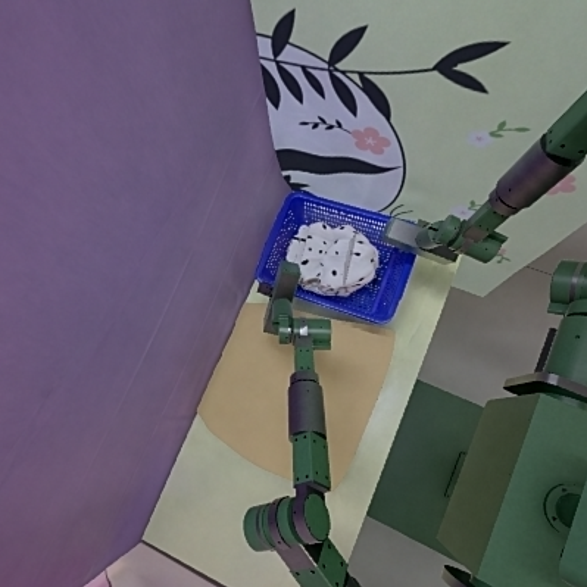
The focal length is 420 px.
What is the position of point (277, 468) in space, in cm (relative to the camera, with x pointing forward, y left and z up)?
(101.4, 4.2, -43.8)

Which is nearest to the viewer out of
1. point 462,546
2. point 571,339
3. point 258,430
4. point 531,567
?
point 531,567

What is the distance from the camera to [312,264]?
1.04 metres

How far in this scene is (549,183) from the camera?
0.60 meters

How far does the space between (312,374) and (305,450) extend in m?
0.14

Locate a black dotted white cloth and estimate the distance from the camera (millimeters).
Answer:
[319,256], 1037 millimeters

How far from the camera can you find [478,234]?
731mm

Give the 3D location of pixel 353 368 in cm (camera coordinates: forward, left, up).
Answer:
(107.8, -15.1, -19.4)

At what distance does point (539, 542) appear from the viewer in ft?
1.87

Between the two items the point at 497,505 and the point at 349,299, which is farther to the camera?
the point at 349,299

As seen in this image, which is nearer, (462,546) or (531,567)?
(531,567)

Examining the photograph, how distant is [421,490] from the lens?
1440mm

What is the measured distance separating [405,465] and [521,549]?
3.080ft

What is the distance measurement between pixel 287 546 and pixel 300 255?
0.68 metres

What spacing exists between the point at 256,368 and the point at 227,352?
0.304ft

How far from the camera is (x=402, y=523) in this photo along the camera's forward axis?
4.634ft

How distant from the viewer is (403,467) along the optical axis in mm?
1466

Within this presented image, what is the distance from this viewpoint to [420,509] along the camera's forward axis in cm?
142.3
